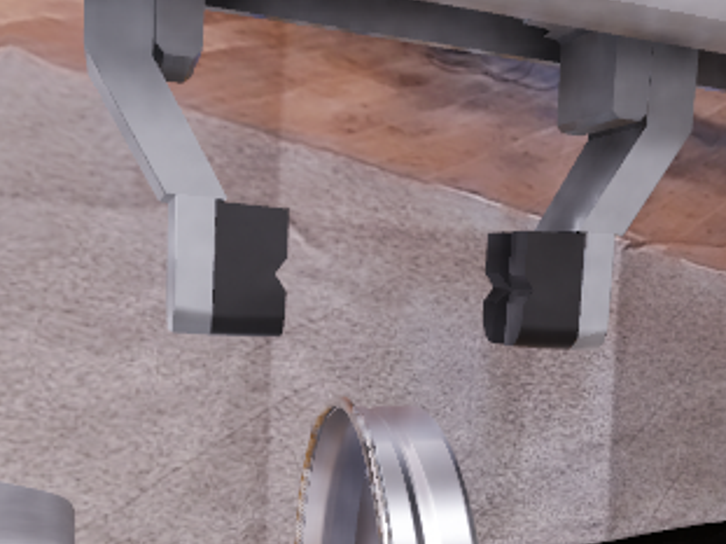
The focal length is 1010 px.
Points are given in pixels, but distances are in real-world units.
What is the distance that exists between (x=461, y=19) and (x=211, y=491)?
41.2cm

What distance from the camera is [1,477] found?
19.45 inches

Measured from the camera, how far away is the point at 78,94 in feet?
1.66

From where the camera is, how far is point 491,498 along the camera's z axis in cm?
60.7

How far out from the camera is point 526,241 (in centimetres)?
14.9

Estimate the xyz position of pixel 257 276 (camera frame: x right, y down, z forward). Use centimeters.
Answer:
(-1.3, 0.1, 14.0)

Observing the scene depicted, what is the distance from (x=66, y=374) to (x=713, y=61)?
1.293 feet

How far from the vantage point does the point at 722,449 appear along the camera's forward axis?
689 mm

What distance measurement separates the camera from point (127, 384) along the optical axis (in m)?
0.52

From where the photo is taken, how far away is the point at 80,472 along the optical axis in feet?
1.67

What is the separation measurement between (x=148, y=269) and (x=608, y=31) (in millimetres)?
398

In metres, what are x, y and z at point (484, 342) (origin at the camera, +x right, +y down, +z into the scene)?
(0.073, 0.042, 0.602)

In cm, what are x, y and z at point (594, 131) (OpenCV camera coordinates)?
(3.8, -2.3, 16.5)

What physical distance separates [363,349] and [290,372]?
0.137 ft

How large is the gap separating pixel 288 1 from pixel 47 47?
36.8 cm

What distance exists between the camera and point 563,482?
2.045 ft

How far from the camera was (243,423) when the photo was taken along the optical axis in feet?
1.79
